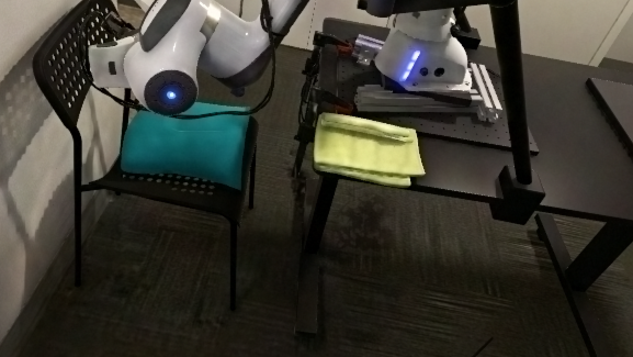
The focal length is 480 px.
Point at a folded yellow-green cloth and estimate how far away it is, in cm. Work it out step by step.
Position in the image: (384, 158)
Edge pixels: (314, 139), (421, 162)
Apparent size = sqrt((421 - 314)**2 + (162 - 139)**2) = 109 px
True size ~ 21.3 cm
Depth = focal length * true size / apparent size = 480 * 21.3 / 109 = 93.8 cm
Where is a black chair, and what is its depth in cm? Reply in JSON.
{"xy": [217, 203], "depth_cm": 116.8}
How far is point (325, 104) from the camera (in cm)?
106.9
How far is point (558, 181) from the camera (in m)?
1.01
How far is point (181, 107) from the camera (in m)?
0.66
